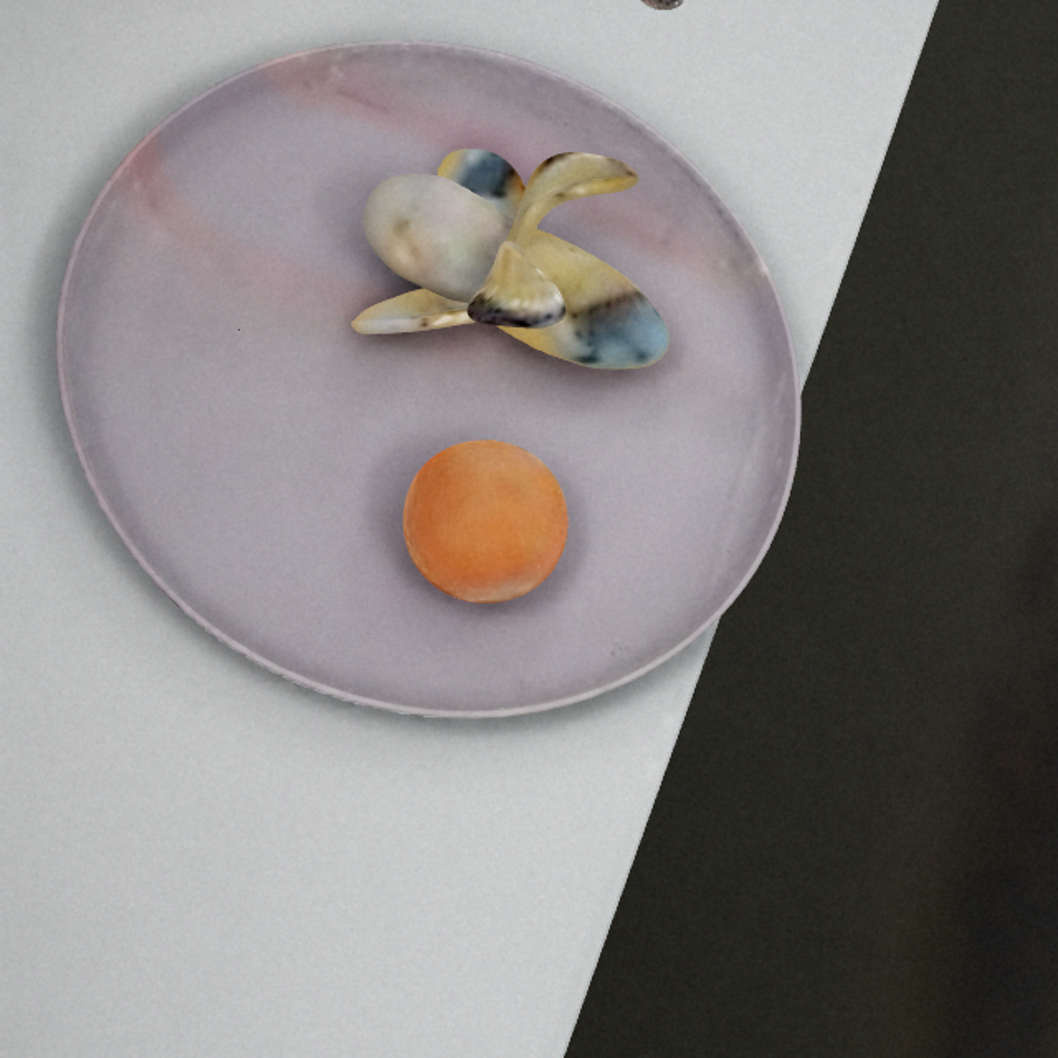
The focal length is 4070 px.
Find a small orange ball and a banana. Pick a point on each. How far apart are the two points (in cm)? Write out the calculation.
Small orange ball: pixel (475, 508), depth ≈ 142.4 cm
Banana: pixel (574, 298), depth ≈ 146.9 cm
Offset in the image plane ≈ 8.2 cm
Depth offset = 146.9 - 142.4 = 4.5 cm
Straight-line distance = sqrt(offset in the image plane^2 + depth offset^2) = sqrt(8.2^2 + 4.5^2) = 9.4 cm
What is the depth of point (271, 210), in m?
1.49
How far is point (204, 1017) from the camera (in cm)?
136.9
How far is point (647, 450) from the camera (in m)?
1.49
